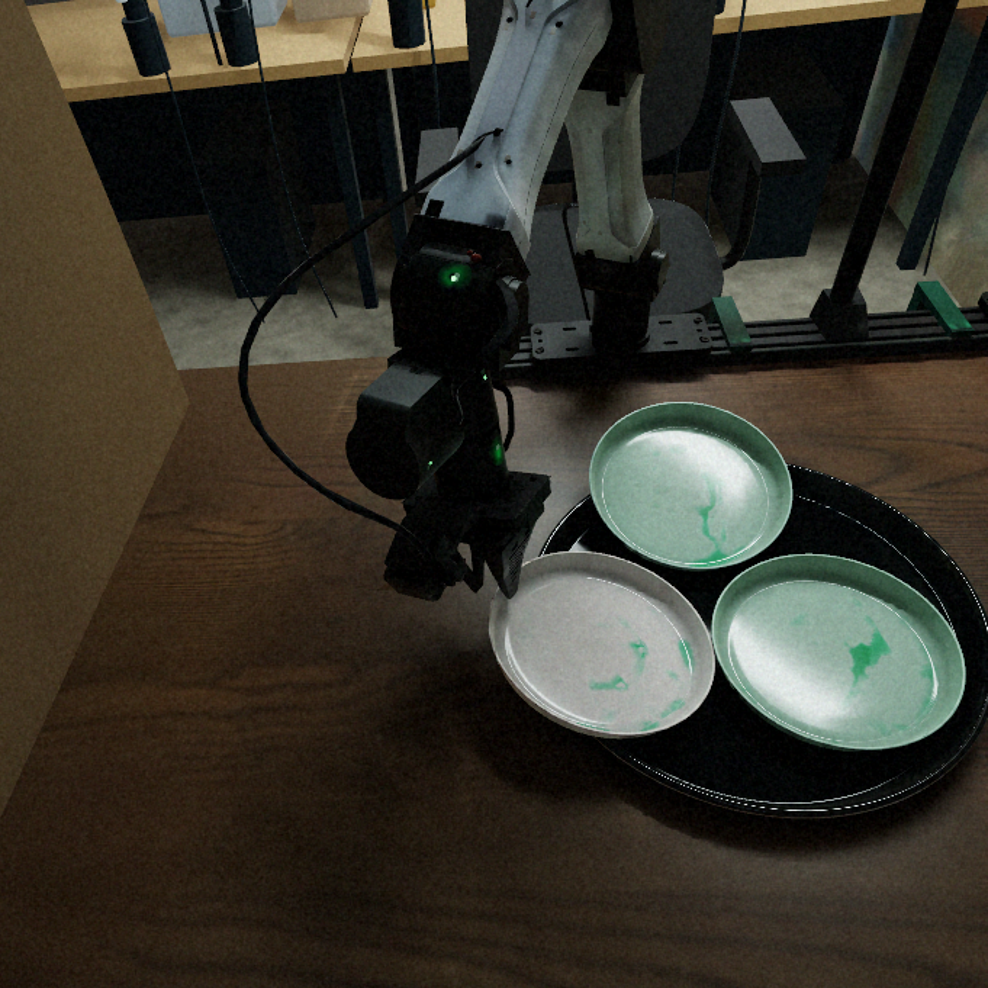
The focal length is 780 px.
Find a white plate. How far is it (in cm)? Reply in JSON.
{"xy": [588, 624], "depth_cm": 66.4}
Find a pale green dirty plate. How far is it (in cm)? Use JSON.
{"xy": [660, 475], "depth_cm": 75.8}
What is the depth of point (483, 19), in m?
1.472
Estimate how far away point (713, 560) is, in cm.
71.4
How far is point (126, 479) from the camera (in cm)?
81.4
